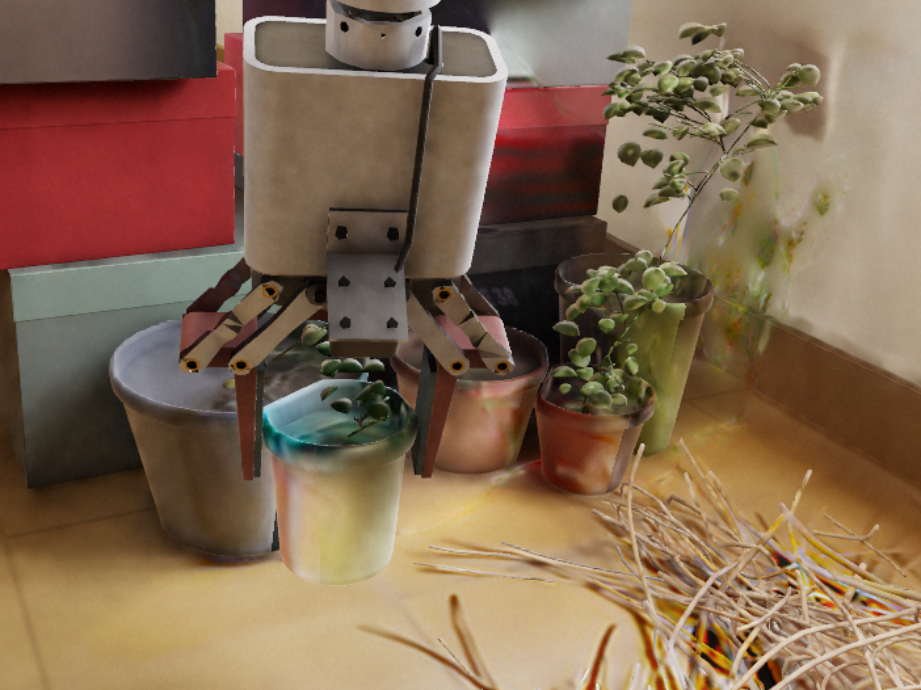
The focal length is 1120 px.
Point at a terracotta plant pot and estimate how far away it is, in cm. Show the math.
Position in the image: (597, 415)
Opposite edges: (573, 493), (629, 259)
Size in pixels = sqrt((629 - 573)**2 + (493 - 259)**2) = 241 px
True size ~ 15.4 cm
Distance from the camera = focal length * true size / size in pixels = 1120 * 15.4 / 241 = 71.6 cm
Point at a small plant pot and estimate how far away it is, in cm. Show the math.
Position in the image: (353, 432)
Opposite edges: (340, 379), (340, 586)
Size in pixels = 586 - 379 = 207 px
True size ~ 9.1 cm
Distance from the camera = focal length * true size / size in pixels = 1120 * 9.1 / 207 = 49.2 cm
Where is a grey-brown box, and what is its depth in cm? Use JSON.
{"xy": [106, 17], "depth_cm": 60.1}
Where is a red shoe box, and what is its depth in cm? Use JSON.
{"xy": [154, 179], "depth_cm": 67.2}
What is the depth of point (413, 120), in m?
0.368
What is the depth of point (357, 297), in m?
0.384
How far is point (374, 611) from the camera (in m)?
0.593
